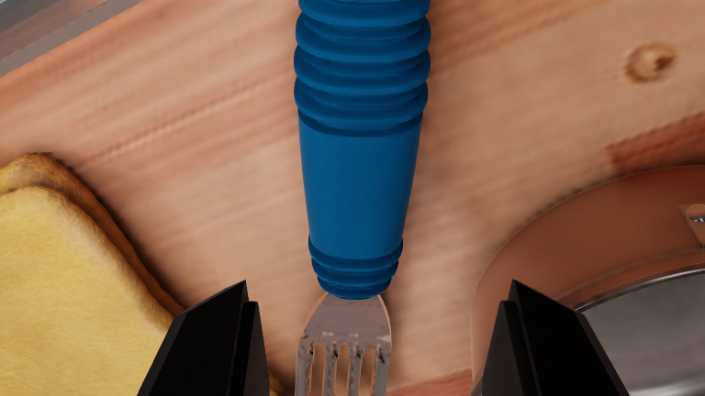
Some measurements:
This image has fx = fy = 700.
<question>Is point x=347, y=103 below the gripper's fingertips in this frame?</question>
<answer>No.</answer>
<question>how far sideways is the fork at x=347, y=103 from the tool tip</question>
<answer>0.4 cm to the left.</answer>
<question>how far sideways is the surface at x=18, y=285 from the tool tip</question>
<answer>7.7 cm to the left.</answer>
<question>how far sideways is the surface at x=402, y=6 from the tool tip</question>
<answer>0.4 cm to the right.</answer>
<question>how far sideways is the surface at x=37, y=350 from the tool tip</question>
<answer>8.2 cm to the left.</answer>
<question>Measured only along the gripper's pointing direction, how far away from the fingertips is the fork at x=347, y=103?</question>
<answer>About 3.4 cm.</answer>
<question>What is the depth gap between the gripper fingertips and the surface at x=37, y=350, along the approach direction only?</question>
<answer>About 3.9 cm.</answer>
